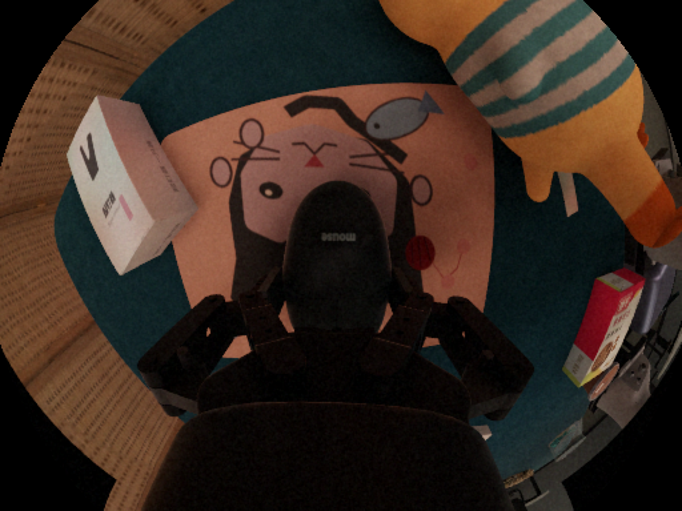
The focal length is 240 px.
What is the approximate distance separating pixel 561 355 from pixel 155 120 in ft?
1.778

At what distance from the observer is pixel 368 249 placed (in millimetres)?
123

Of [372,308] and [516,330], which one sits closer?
[372,308]

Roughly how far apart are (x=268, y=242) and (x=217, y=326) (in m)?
0.080

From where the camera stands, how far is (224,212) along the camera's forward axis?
16.2 centimetres

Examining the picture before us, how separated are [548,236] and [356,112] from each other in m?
0.203

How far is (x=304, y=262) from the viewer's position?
0.406ft

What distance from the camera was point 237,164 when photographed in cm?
15.2

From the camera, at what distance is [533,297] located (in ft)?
0.622

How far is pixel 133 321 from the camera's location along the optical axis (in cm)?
19.9

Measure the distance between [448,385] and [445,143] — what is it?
6.03 inches

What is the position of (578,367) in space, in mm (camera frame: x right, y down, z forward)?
(335, 158, 196)

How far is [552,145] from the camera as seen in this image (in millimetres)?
79

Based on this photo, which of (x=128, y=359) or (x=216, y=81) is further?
(x=128, y=359)

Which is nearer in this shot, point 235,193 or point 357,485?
point 357,485

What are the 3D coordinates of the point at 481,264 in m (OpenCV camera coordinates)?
(0.115, 0.007, 0.175)

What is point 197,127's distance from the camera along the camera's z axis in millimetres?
142
